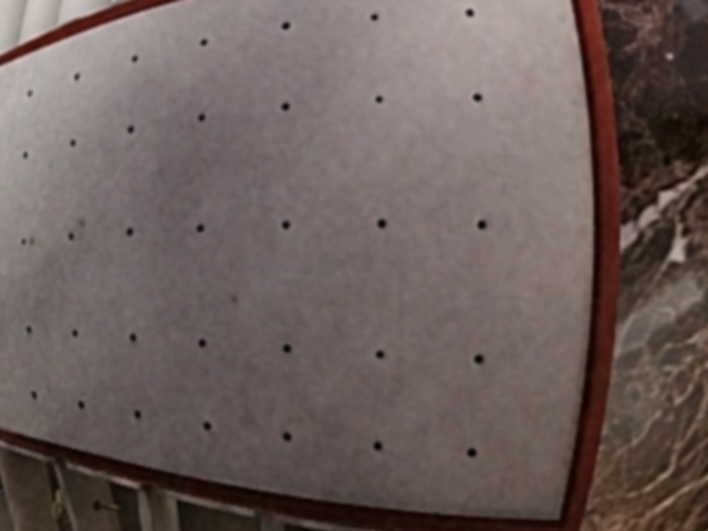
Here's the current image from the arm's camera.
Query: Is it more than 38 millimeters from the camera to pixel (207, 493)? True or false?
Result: true
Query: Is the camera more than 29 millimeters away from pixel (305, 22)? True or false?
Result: true
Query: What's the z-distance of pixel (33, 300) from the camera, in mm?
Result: approximately 82 millimeters
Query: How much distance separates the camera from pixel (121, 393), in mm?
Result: approximately 78 millimeters
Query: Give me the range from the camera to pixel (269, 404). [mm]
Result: approximately 72 millimeters
